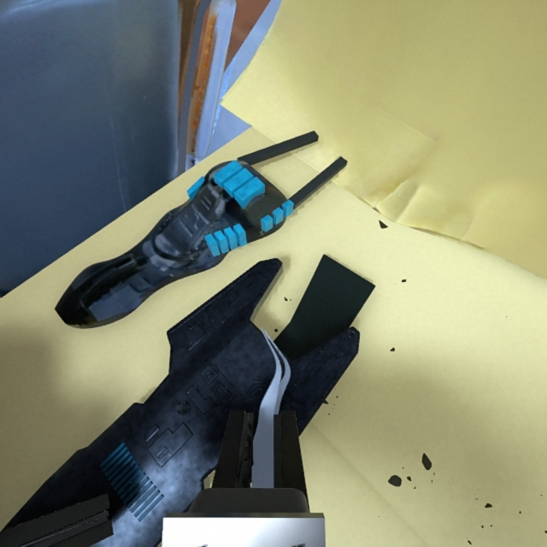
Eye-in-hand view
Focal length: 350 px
Prompt: Roughly how far is the spot at pixel column 4, row 93 from the curved silver tweezers at column 273, row 393 in the actual scene?
Response: 0.454 metres

Prompt: is the curved silver tweezers at column 273, row 393 nearer to camera compared to the spot at pixel column 479, row 185
(yes/no)
Response: Yes

Prompt: What's the distance from my viewpoint to the spot at pixel column 501, row 255?
Response: 0.274 metres

Prompt: From the viewpoint of this shot, is the spot at pixel column 56, row 35 under 0.6 metres away? (yes/no)
Response: Yes

Prompt: Which is farther out, the spot at pixel column 509, row 84 or the spot at pixel column 128, row 207?
Response: The spot at pixel column 128, row 207

Prompt: Depth reading at the spot at pixel column 147, row 4?
Response: 0.436 metres

